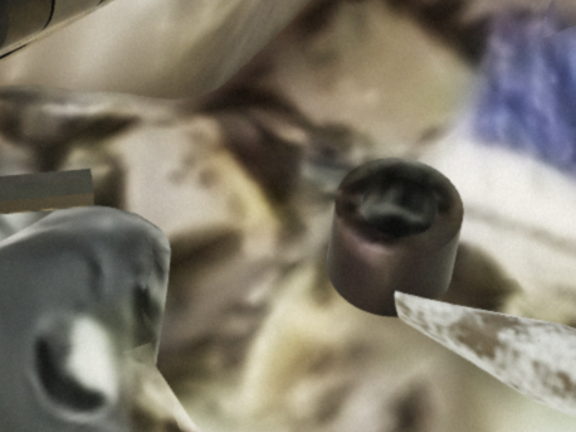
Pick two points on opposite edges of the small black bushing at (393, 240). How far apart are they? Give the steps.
Actual size ≈ 3.0 cm
Edge pixels: (383, 315), (406, 158)
Size in pixels = sqrt((406 - 383)^2 + (315 - 158)^2) = 159 px
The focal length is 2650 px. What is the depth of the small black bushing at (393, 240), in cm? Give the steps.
Depth = focal length * actual size / size in pixels = 2650 * 3.0 / 159 = 50.0 cm
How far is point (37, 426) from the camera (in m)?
0.48
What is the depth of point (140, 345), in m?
0.50
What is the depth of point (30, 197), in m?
0.40
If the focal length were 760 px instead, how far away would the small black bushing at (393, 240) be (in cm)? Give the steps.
Depth = focal length * actual size / size in pixels = 760 * 3.0 / 159 = 14.3 cm
